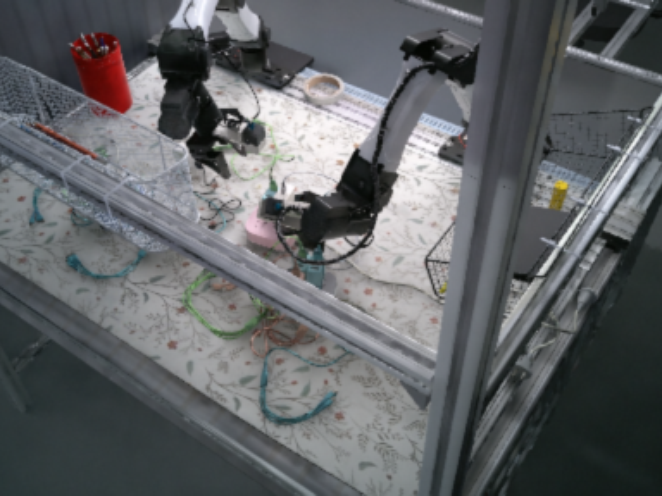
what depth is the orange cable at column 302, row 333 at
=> 1.28 m
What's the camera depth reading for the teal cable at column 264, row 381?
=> 1.22 m
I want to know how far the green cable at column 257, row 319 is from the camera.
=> 1.28 m
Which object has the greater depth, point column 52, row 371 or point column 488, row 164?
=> Point column 52, row 371
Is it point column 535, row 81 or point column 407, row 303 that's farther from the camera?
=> Point column 407, row 303
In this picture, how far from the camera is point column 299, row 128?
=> 1.67 m
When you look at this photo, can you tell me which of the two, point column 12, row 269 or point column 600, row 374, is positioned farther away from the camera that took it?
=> Point column 600, row 374
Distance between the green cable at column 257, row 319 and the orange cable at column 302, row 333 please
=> 0.08 m
